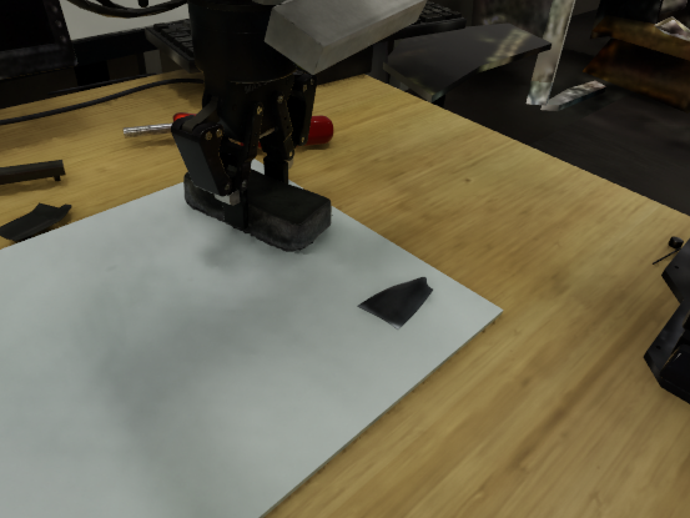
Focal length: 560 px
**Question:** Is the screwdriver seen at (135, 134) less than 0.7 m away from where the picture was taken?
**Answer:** yep

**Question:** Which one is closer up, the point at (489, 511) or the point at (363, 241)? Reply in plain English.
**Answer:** The point at (489, 511) is the nearer one.

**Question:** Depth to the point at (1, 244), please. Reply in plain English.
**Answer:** The camera is 0.444 m from the point at (1, 244).

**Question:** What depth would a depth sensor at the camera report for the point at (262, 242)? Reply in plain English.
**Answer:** Its depth is about 0.459 m.

